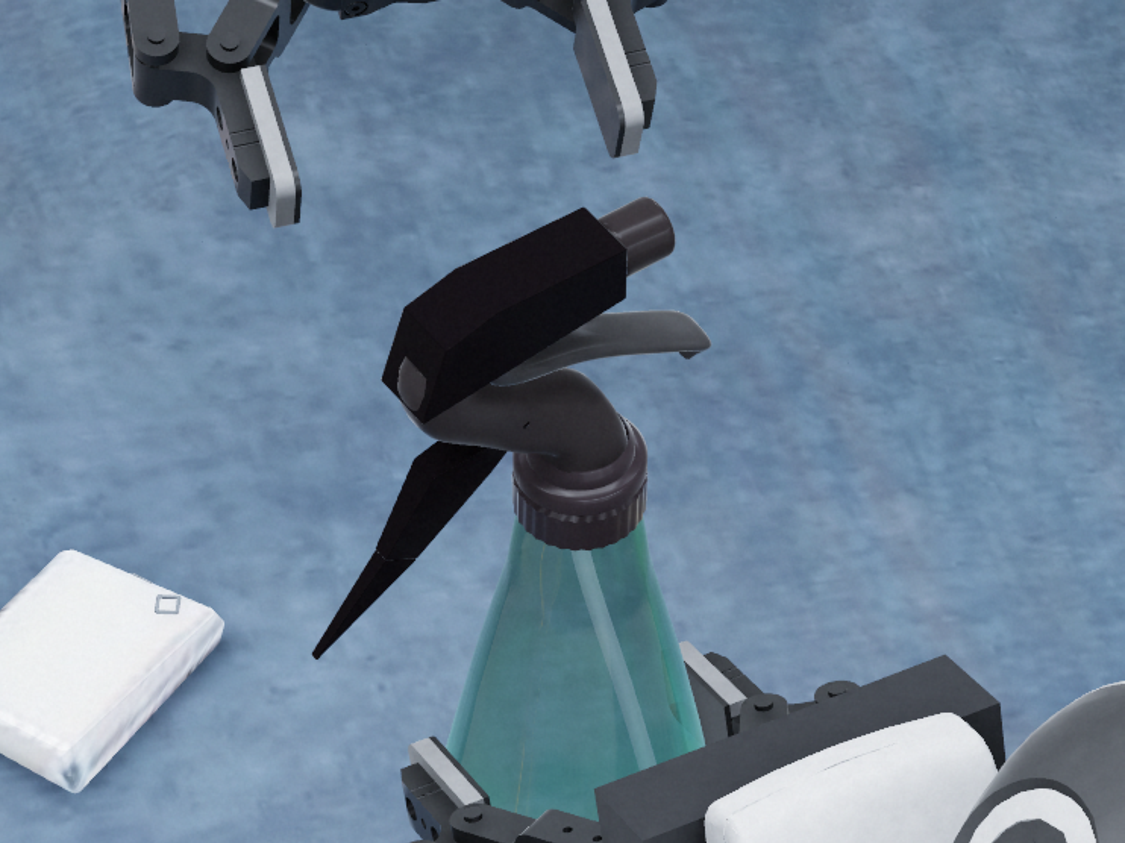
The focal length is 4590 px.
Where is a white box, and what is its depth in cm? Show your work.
Location: (52, 695)
Opposite edges: (10, 600), (143, 724)
Size in pixels = sqrt((143 - 10)^2 + (724 - 600)^2) = 182 px
Real size ≈ 5.7 cm
Depth = focal length * real size / size in pixels = 4590 * 5.7 / 182 = 143.8 cm
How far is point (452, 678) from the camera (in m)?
1.416
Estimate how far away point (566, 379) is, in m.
1.074
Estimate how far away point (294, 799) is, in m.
1.388
